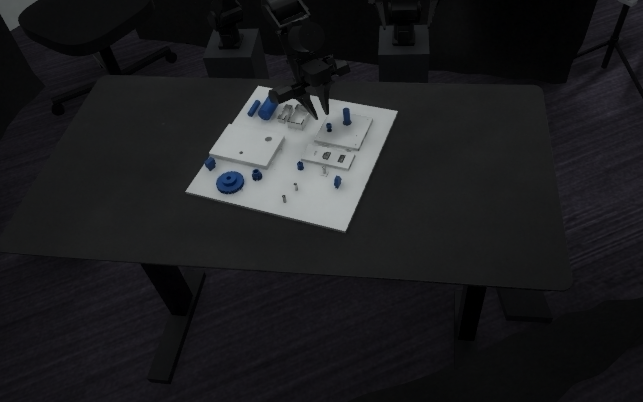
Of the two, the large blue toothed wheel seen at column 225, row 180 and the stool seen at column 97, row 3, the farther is the stool.
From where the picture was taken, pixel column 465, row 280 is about one hundred seven centimetres away.
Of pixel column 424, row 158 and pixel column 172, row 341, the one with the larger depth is pixel column 172, row 341.
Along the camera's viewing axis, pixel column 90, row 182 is one hundred thirty-four centimetres out.
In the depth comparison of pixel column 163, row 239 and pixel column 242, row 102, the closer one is pixel column 163, row 239.
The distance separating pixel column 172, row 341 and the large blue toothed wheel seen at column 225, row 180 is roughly eighty-two centimetres.
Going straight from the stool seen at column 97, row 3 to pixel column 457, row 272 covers two hundred two centimetres.
